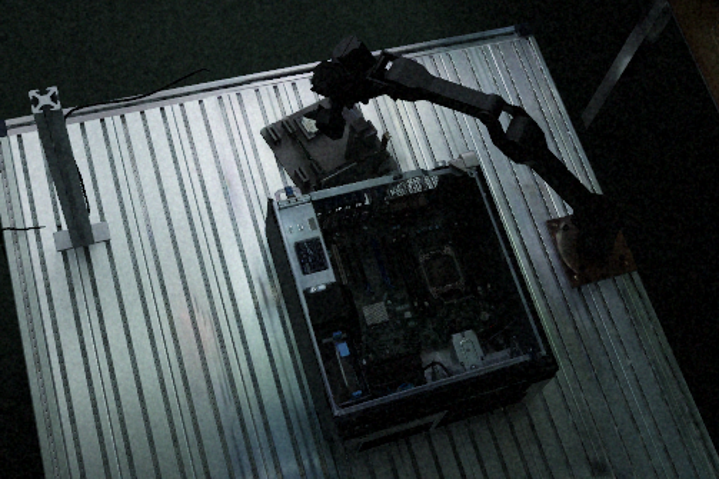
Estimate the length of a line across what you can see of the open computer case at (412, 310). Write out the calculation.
Physical size ≈ 47.2 cm
Endpoints: (372, 178), (447, 424)
Size in the image = √((447 − 372)² + (424 − 178)²) = 257 px
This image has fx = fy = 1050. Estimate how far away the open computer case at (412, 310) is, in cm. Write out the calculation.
Distance from the camera = focal length × physical size ÷ size in the image = 1050 × 47.2 ÷ 257 = 192.8 cm
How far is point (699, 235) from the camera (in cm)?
325.6
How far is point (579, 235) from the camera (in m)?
2.172
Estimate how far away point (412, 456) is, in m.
1.942
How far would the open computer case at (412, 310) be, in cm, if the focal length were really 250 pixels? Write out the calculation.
Distance from the camera = focal length × physical size ÷ size in the image = 250 × 47.2 ÷ 257 = 45.9 cm
